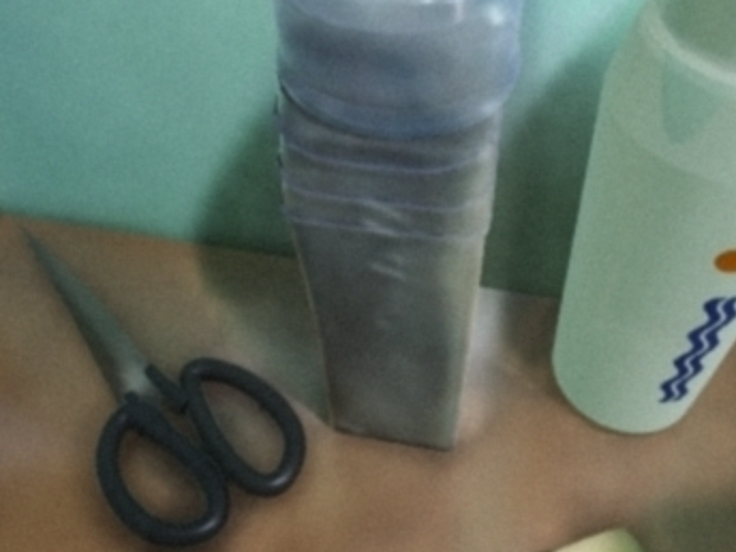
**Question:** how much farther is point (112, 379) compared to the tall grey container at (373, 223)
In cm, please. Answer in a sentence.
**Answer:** From the viewpoint, point (112, 379) is farther than the tall grey container at (373, 223) by approximately 11.8cm.

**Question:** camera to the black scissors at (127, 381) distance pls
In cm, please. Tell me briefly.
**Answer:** The black scissors at (127, 381) are at a depth of 33.4cm.

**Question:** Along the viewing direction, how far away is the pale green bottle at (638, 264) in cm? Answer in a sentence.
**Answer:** Looking through the camera, the pale green bottle at (638, 264) is about 23.6cm away.

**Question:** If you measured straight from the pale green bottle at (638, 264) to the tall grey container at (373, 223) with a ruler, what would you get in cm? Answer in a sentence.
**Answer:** The distance separating the pale green bottle at (638, 264) and the tall grey container at (373, 223) is roughly 8.8cm.

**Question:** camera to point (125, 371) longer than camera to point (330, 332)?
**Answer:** yes

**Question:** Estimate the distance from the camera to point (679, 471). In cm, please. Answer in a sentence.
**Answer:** Seen from the camera, point (679, 471) lies at a depth of 30.1cm.

